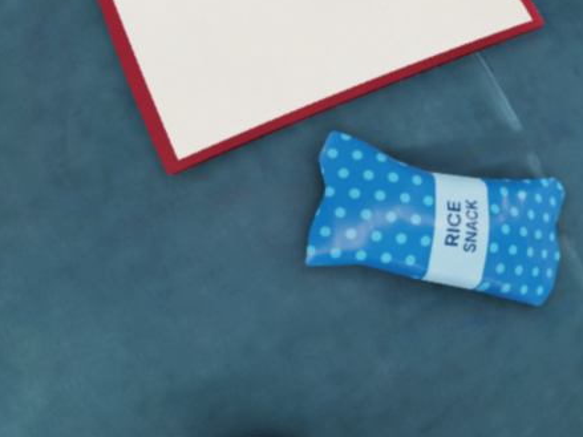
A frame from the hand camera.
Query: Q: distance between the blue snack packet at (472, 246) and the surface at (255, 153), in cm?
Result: 10.8 cm
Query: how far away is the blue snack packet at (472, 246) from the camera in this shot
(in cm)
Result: The blue snack packet at (472, 246) sits about 21.2 cm away.
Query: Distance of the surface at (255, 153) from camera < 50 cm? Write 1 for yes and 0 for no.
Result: 1
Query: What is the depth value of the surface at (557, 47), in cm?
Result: It's about 24.2 cm away.
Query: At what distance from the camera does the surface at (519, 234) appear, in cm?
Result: Maybe 21.4 cm.
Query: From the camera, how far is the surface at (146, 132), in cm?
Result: About 22.8 cm.
